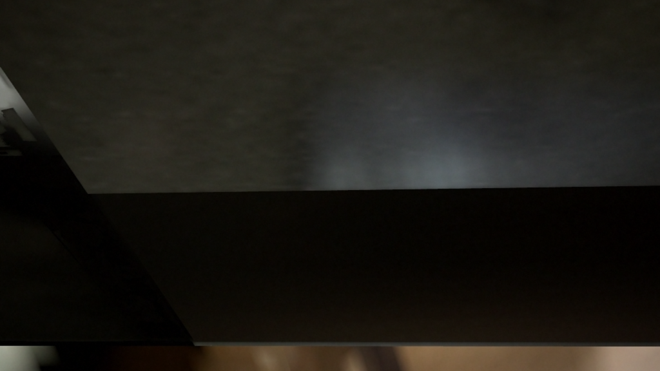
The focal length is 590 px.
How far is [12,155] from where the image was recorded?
3.595 ft

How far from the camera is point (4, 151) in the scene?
108.7 centimetres
